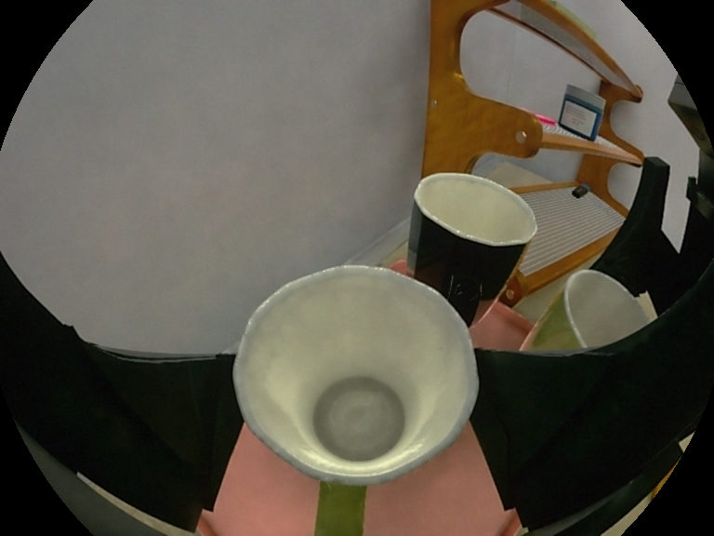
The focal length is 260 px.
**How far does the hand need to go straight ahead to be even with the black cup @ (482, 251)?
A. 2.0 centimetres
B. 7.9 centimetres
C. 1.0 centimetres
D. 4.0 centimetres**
D.

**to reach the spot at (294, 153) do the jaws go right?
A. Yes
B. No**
B.

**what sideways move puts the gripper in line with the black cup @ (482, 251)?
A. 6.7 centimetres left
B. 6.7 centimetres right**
B.

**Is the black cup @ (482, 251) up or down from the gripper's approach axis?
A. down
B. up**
B.

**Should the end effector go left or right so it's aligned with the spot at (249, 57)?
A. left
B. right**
A.

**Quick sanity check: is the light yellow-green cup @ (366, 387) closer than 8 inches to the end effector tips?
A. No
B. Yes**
B.

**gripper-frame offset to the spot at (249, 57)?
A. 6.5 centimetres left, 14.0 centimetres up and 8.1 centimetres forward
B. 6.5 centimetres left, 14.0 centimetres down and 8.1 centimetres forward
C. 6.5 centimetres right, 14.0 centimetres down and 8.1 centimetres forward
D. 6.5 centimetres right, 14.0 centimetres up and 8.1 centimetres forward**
A.

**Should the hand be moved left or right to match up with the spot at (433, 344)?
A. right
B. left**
A.

